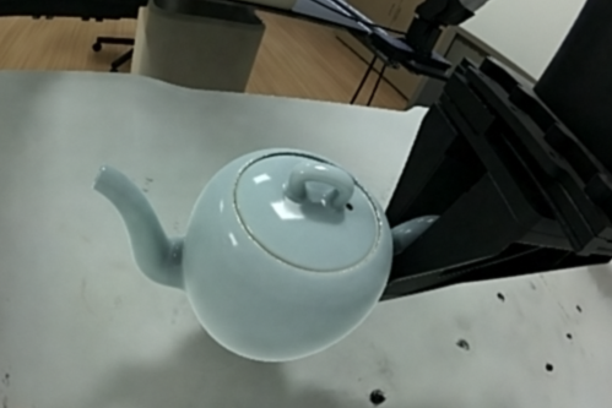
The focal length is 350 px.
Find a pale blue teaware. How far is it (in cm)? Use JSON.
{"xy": [309, 216], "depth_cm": 9.3}
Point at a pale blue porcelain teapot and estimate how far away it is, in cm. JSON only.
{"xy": [207, 260], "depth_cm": 9.0}
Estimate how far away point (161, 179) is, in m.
0.23
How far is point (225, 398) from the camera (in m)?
0.13
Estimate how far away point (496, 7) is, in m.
1.41
